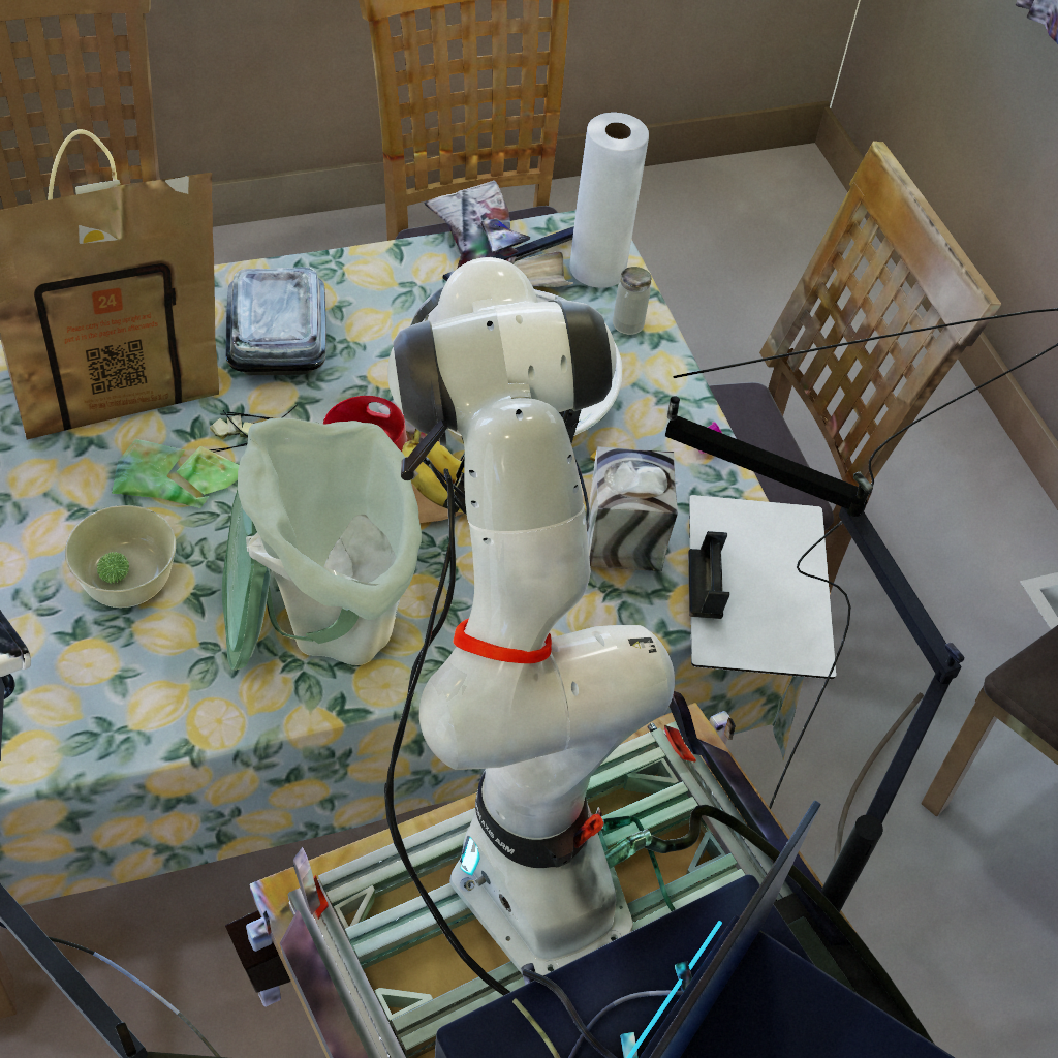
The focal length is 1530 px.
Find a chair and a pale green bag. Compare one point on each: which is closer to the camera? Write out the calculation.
Chair: at (947, 276), depth ≈ 235.8 cm
Pale green bag: at (306, 503), depth ≈ 204.4 cm
Depths: 204.4 < 235.8
Closer: pale green bag
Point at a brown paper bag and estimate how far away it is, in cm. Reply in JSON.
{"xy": [92, 257], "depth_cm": 208.7}
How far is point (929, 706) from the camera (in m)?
1.748
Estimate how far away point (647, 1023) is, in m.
1.477
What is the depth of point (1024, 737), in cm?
251.3
